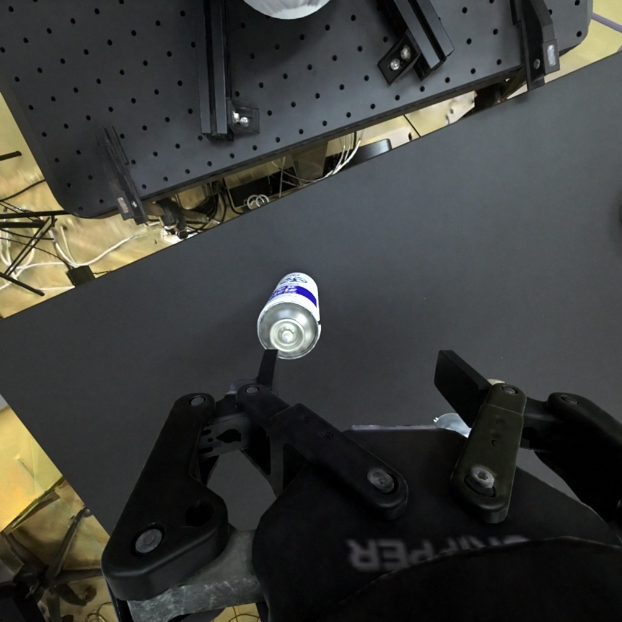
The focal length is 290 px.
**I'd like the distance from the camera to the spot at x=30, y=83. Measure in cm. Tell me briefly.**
Around 34.5 centimeters.

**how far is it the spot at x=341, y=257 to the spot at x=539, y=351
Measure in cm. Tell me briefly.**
It's about 34.3 centimeters.

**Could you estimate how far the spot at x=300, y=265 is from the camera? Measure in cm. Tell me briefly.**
Estimated at 42.3 centimeters.

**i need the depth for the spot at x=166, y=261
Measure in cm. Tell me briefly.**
I'd estimate 42.3 centimeters.

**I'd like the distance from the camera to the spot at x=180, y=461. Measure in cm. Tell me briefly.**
I'd say 7.8 centimeters.

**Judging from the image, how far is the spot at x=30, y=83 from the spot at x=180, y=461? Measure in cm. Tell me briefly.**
Estimated: 50.2 centimeters.

